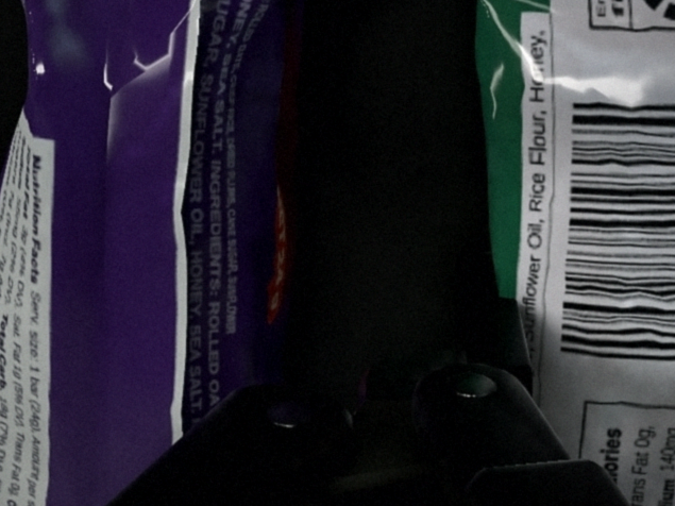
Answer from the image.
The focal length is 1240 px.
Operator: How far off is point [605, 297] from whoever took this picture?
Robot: 5.8 inches.
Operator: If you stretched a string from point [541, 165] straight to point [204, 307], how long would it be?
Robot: 1.7 inches.
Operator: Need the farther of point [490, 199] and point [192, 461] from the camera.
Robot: Point [490, 199].
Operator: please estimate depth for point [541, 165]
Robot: 5.8 inches.
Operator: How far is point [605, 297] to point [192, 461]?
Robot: 2.3 inches.
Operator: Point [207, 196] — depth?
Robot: 5.9 inches.
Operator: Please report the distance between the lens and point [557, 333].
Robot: 5.9 inches.
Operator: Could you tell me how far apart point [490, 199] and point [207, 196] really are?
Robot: 1.3 inches.
